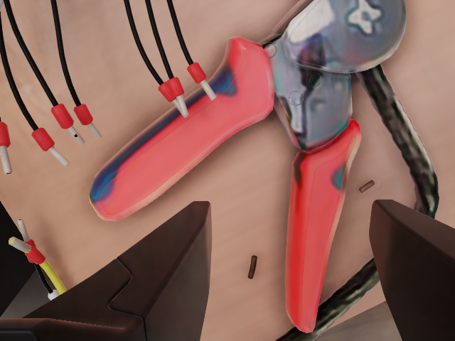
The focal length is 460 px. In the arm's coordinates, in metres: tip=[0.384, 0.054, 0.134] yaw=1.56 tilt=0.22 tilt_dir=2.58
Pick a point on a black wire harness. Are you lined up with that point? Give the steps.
Black wire harness: at (421, 158)
Where the gripper would land: (234, 138)
Gap right in the picture: about 0.095 m
Gap up in the picture: about -0.011 m
Picture right, in the arm's axes = (cos(yaw), sin(yaw)) = (cos(1.56), sin(1.56)) = (0.011, 1.000)
Picture up, in the arm's axes = (-sin(yaw), cos(yaw)) = (-1.000, 0.011)
Move = gap right * picture right + gap up * picture up = 0.095 * (0.011, 1.000) + (-0.011) * (-1.000, 0.011) = (0.012, 0.095) m
Goal = tip + move = (0.384, 0.054) + (0.012, 0.095) = (0.396, 0.149) m
Length of the move = sqrt(0.012^2 + 0.095^2) = 0.096 m
Lined up (within 0.02 m)? 0.096 >= 0.02, so no
